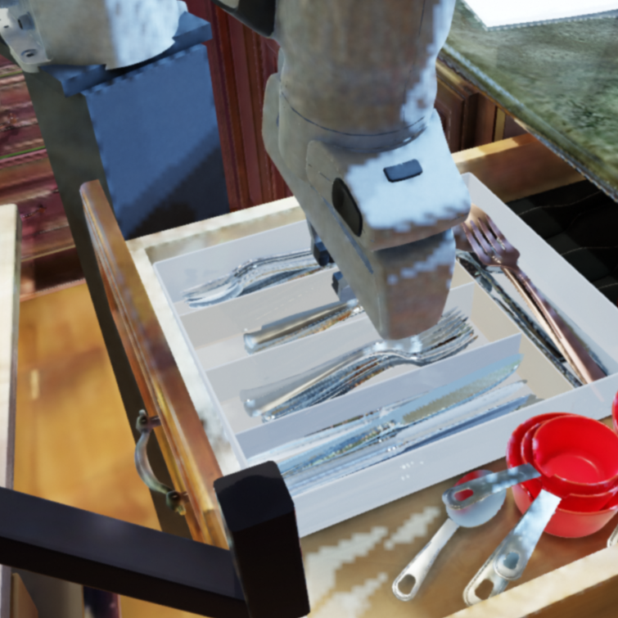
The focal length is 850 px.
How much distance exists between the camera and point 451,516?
0.59m

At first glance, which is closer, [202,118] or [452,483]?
[452,483]

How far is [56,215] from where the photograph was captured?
1.89 metres

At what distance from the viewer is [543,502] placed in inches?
21.67

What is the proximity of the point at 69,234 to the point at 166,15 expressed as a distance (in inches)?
46.47

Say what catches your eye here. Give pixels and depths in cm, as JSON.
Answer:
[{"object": "table knife", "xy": [304, 460], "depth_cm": 61.8}, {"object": "serving utensils", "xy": [586, 365], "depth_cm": 68.0}, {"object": "measuring cup", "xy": [524, 543], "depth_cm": 52.4}, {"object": "fork", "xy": [304, 383], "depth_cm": 66.5}, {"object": "red measuring cups", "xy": [575, 447], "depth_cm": 61.8}]

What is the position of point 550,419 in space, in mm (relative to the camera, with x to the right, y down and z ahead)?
(172, 79, 605)

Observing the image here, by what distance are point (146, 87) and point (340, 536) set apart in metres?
0.48

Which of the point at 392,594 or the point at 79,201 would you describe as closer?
the point at 392,594

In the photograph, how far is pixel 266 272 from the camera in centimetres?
76.8

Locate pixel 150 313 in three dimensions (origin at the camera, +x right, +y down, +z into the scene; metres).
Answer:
(-0.114, 0.004, 0.609)

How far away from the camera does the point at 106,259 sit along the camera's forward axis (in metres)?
0.67

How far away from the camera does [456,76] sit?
0.88 meters

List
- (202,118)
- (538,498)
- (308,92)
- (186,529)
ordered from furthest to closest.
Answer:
(186,529) > (202,118) > (538,498) > (308,92)

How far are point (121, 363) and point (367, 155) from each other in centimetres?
75.1

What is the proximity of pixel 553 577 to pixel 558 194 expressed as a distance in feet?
1.62

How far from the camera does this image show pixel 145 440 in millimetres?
619

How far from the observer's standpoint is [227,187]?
1981 mm
